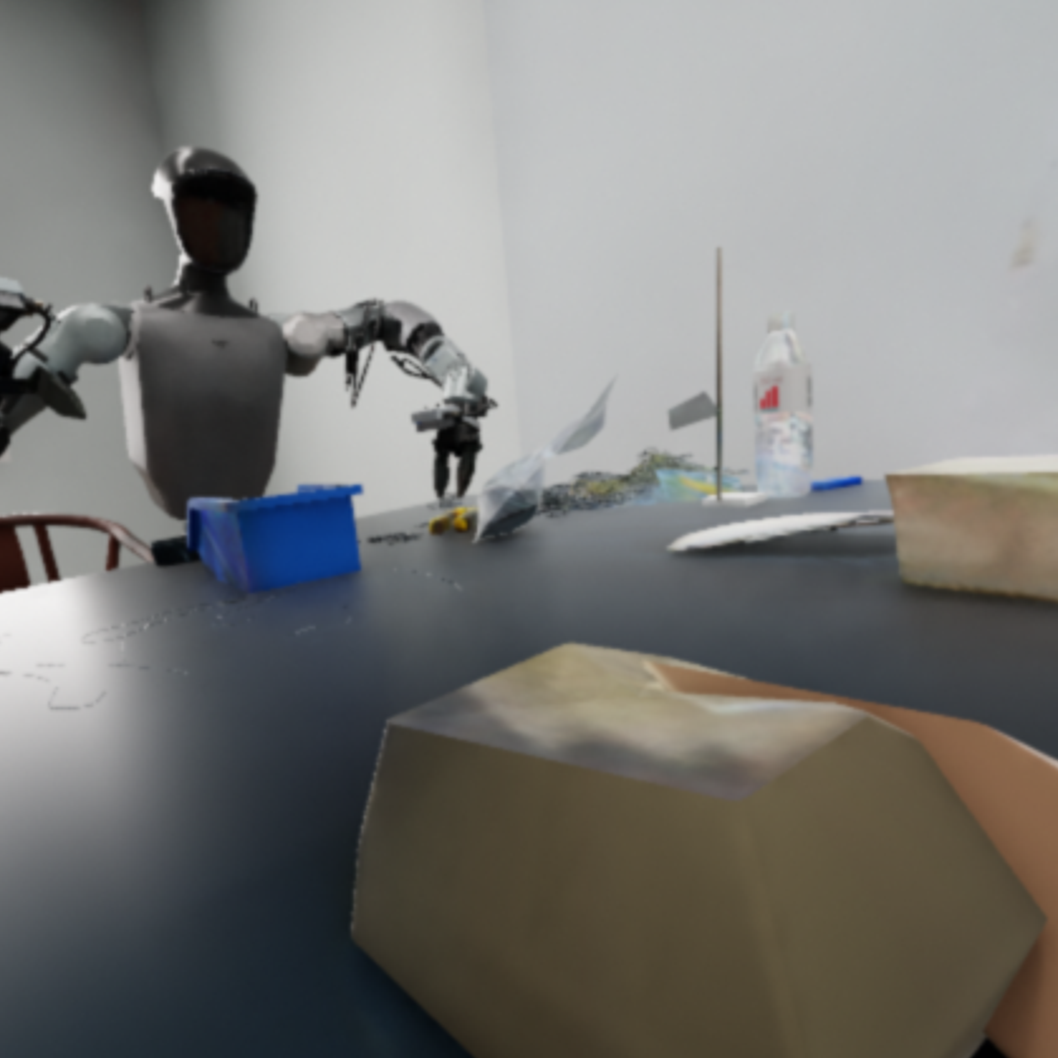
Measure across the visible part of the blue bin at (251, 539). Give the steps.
Actual size ≈ 8.0 cm
Opposite edges: (272, 494), (283, 585)
Size in the image = √((283 - 272)² + (585 - 494)²) = 92 px
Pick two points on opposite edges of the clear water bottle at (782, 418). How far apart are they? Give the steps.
Actual size ≈ 20.1 cm
Opposite edges: (782, 330), (782, 496)
Size in the image = 496 - 330 = 166 px
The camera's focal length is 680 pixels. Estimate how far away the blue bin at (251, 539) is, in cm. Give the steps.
Depth = focal length × actual size / size in the image = 680 × 8.0 / 92 = 59.1 cm
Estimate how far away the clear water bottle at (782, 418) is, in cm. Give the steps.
Depth = focal length × actual size / size in the image = 680 × 20.1 / 166 = 82.3 cm
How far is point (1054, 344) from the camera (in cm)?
139.9
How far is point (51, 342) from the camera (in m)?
0.81
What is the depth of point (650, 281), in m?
1.90
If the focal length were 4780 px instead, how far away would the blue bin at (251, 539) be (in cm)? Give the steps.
Depth = focal length × actual size / size in the image = 4780 × 8.0 / 92 = 415.7 cm
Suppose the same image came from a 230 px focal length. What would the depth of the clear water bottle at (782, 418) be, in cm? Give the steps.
Depth = focal length × actual size / size in the image = 230 × 20.1 / 166 = 27.8 cm
